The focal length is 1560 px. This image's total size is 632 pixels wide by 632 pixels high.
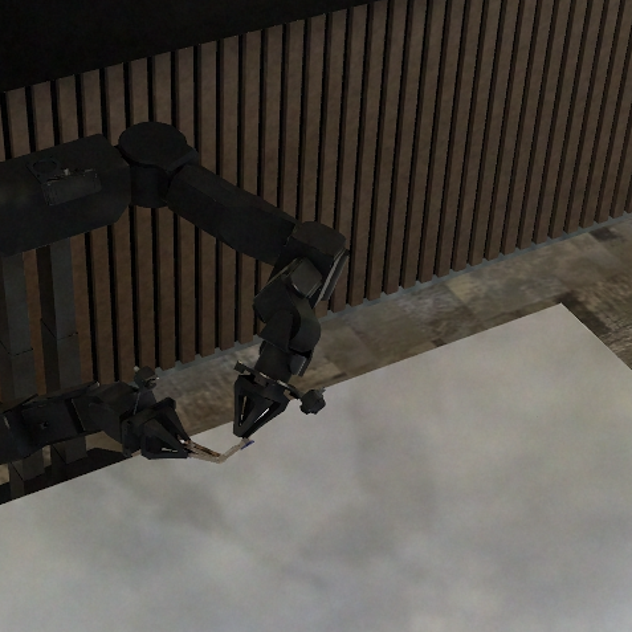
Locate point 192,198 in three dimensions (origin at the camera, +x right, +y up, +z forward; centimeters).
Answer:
(-21.1, 20.2, 266.7)

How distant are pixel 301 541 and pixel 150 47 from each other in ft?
4.859

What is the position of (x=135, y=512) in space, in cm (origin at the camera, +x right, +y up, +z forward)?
(-28.9, -31.4, 250.9)

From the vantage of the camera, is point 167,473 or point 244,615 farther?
point 167,473

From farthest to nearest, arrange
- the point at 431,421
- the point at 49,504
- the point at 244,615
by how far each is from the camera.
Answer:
the point at 431,421 → the point at 49,504 → the point at 244,615

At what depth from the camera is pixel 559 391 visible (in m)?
2.774

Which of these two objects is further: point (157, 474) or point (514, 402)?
point (514, 402)

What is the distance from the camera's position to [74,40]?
3425 mm

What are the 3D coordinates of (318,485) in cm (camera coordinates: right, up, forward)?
(0.4, -27.9, 257.1)

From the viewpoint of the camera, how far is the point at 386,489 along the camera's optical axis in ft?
8.435

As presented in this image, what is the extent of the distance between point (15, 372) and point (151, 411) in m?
0.618

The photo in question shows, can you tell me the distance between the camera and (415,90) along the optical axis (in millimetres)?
4107

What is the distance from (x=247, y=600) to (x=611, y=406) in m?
0.778

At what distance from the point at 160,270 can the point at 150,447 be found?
5.349 feet

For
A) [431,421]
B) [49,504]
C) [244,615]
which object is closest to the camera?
[244,615]

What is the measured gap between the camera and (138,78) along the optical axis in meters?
3.625

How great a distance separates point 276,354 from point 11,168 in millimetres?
634

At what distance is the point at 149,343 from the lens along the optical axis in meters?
4.153

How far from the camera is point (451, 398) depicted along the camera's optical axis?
274.8 cm

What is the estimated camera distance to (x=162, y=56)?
142.59 inches

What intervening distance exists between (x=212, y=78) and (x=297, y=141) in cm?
35.0

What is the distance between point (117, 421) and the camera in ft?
7.999

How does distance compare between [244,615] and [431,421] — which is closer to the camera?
[244,615]
